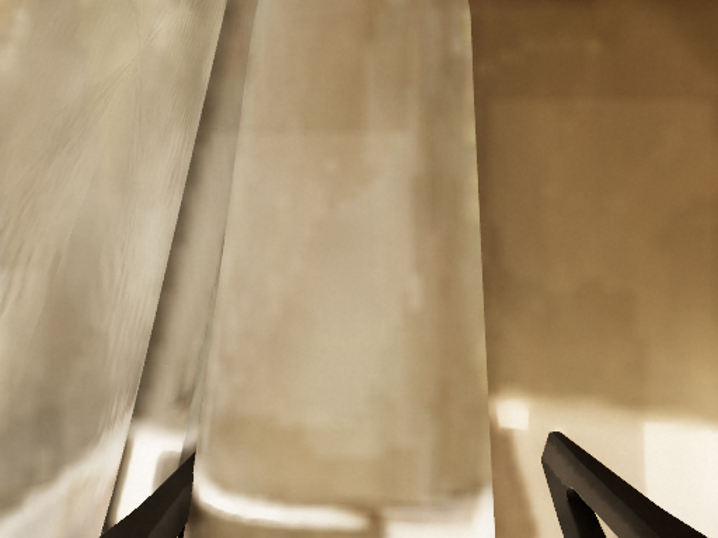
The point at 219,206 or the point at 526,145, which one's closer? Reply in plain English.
The point at 219,206 is closest.
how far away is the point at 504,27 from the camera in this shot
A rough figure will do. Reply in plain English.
The camera is 7 in from the point at 504,27.
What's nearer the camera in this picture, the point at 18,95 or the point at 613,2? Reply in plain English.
That's the point at 18,95.
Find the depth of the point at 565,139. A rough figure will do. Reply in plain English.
Somewhere near 6 in.
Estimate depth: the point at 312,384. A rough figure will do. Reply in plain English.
The depth is 4 in.
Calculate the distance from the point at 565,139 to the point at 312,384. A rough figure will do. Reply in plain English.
6 in or so.
